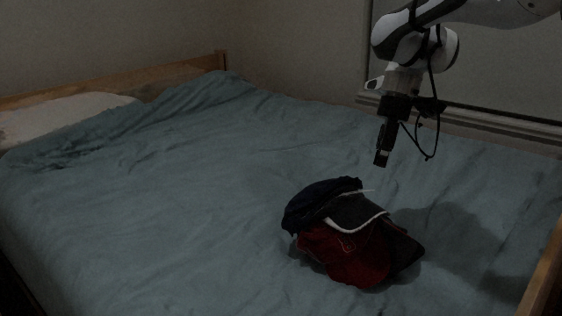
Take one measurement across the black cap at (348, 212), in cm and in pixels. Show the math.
Physical size ≈ 17.1 cm
Edge pixels: (311, 217), (384, 209)
Size in the image = √((384 - 311)² + (217 - 209)²) = 73 px
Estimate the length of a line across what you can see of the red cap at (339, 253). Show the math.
Physical size ≈ 18.3 cm
Edge pixels: (310, 255), (388, 251)
Size in the image = √((388 - 310)² + (255 - 251)²) = 78 px
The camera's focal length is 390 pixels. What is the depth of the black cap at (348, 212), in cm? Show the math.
Depth = focal length · physical size / size in the image = 390 · 17.1 / 73 = 91.4 cm
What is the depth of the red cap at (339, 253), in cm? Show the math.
Depth = focal length · physical size / size in the image = 390 · 18.3 / 78 = 91.5 cm
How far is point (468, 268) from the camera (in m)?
0.923
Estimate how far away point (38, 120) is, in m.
1.576
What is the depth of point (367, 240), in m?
0.898
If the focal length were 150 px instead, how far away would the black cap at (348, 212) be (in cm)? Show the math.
Depth = focal length · physical size / size in the image = 150 · 17.1 / 73 = 35.1 cm
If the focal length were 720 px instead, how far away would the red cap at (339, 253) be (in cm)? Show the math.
Depth = focal length · physical size / size in the image = 720 · 18.3 / 78 = 168.9 cm
